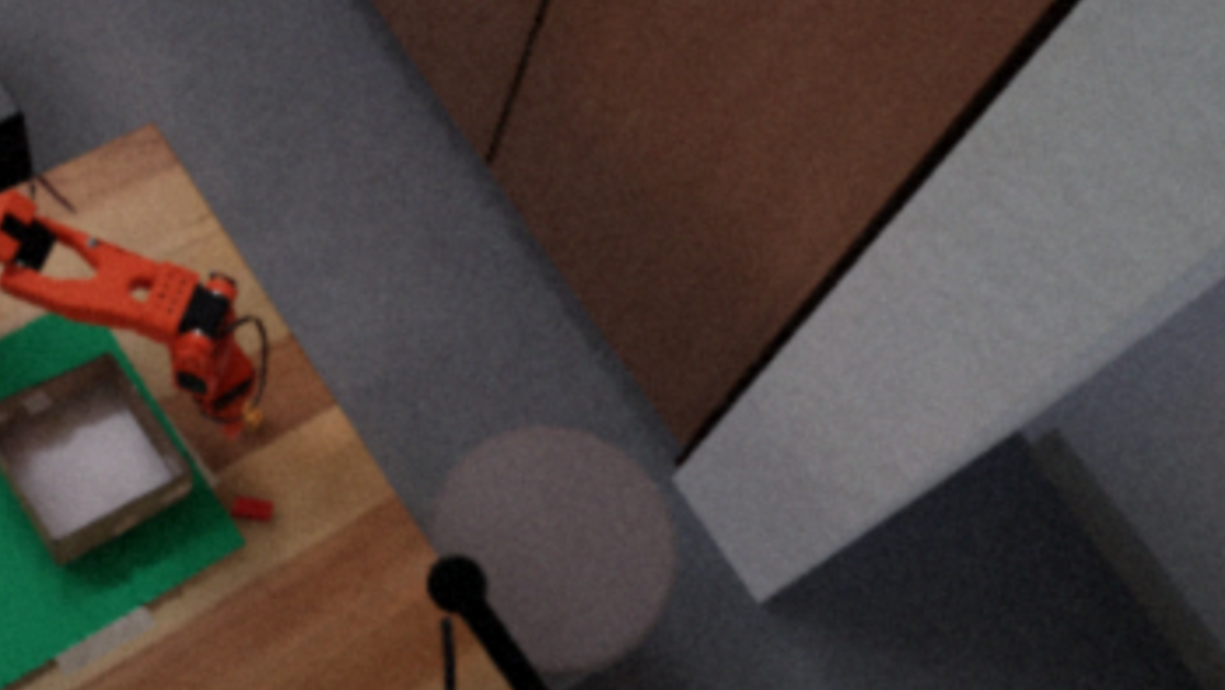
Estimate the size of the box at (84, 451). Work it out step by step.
Physical span ≈ 13.2 cm
Edge pixels: (45, 382), (129, 528)
Span in the image = sqrt((129 - 45)^2 + (528 - 382)^2) = 168 px
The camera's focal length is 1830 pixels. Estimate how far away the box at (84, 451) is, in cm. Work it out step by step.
Depth = focal length * physical span / span in the image = 1830 * 13.2 / 168 = 143.8 cm
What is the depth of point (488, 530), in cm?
192.5
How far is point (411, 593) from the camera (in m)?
1.483
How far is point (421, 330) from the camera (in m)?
2.350
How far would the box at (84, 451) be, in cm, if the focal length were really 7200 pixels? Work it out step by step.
Depth = focal length * physical span / span in the image = 7200 * 13.2 / 168 = 565.7 cm
